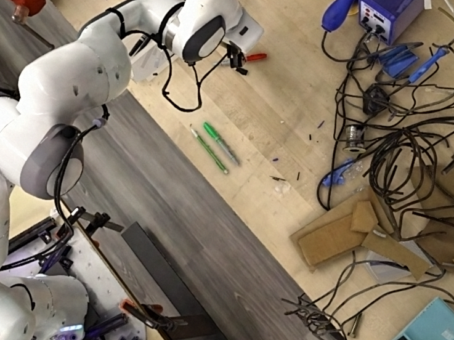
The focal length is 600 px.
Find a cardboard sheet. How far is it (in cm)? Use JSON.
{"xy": [335, 235], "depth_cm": 130.4}
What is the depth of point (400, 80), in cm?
140.7
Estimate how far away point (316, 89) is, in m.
1.43
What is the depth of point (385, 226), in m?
1.30
